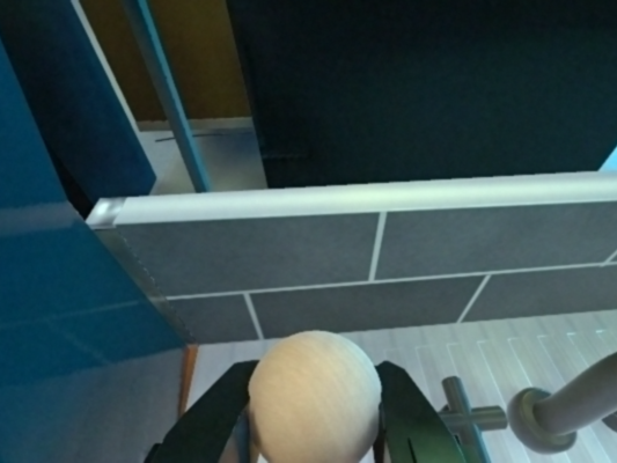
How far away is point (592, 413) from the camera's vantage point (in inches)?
4.19

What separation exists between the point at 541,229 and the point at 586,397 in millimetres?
63

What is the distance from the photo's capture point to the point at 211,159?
4.236 ft

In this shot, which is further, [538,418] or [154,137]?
[154,137]

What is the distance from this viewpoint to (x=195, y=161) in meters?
1.030

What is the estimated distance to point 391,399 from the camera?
8.7 centimetres

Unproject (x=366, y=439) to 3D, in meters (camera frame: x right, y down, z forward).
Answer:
(0.016, 0.056, 0.082)

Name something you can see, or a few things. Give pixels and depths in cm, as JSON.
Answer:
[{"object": "wooden ball", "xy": [327, 381], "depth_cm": 8.2}]

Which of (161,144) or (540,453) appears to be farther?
(161,144)

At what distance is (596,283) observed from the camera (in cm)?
15.5

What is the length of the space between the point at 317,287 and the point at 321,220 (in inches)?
1.71

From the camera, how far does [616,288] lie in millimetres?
160

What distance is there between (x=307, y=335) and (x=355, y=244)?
42mm

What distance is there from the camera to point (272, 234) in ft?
0.383

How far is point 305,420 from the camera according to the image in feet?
0.256

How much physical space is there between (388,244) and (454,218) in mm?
27

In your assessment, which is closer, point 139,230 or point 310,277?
point 139,230

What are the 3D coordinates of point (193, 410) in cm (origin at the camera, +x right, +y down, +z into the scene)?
(-3.0, 4.8, 8.4)
